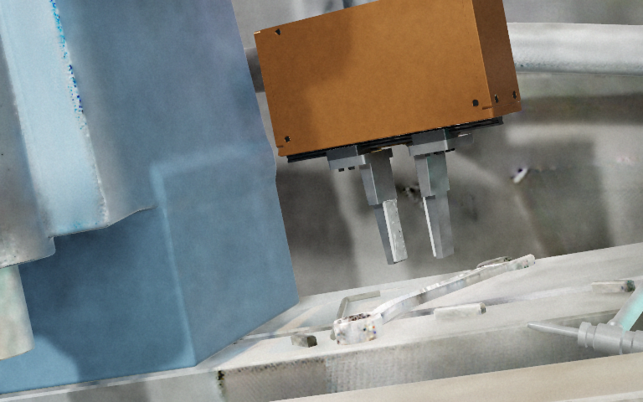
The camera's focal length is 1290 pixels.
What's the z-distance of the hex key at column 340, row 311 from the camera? about 840 millimeters
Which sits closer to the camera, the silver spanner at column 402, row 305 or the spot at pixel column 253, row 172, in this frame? the silver spanner at column 402, row 305
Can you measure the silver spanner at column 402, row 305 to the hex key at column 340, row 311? about 77 millimeters
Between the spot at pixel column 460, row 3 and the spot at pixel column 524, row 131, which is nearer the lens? the spot at pixel column 460, row 3
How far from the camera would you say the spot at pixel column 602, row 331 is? about 606 millimeters
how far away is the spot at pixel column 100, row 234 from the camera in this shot about 771 millimeters
